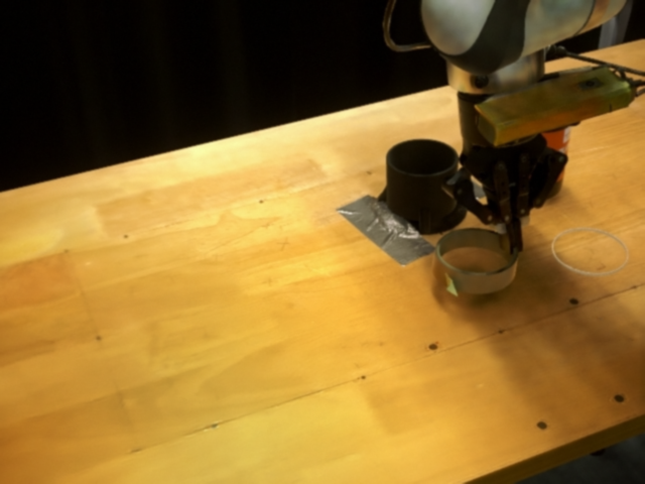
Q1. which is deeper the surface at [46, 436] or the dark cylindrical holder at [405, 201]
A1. The dark cylindrical holder at [405, 201]

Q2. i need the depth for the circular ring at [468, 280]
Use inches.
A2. 36.8 inches

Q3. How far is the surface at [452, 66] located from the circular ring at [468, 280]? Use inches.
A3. 8.1 inches

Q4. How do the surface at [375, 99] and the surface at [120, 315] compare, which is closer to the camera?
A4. The surface at [120, 315]

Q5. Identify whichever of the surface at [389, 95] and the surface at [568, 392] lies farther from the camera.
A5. The surface at [389, 95]

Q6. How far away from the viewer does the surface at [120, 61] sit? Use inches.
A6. 54.5 inches

